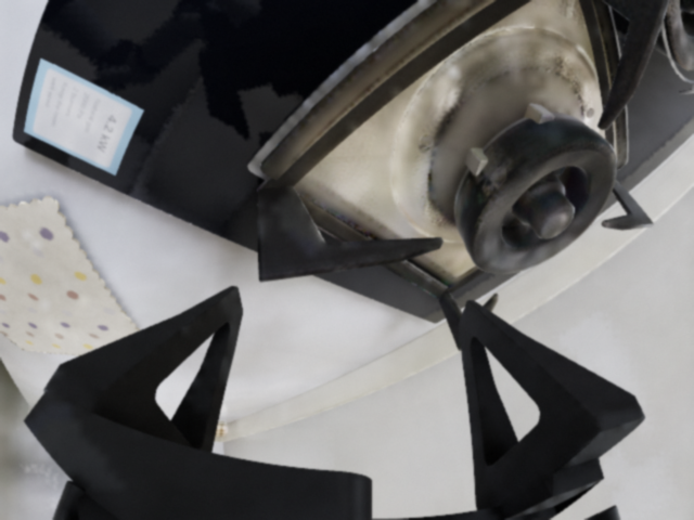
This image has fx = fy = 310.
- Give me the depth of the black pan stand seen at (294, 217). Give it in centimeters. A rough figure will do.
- 14 centimeters or so.
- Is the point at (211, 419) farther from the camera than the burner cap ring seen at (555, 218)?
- No.
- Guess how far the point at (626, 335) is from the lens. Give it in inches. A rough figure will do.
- The depth is 9 inches.
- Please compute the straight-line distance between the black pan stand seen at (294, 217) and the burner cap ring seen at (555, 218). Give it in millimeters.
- Roughly 155 millimeters.
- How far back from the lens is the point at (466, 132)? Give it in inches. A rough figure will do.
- I'd say 6 inches.
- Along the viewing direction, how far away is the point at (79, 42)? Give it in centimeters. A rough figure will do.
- Estimated at 7 centimeters.
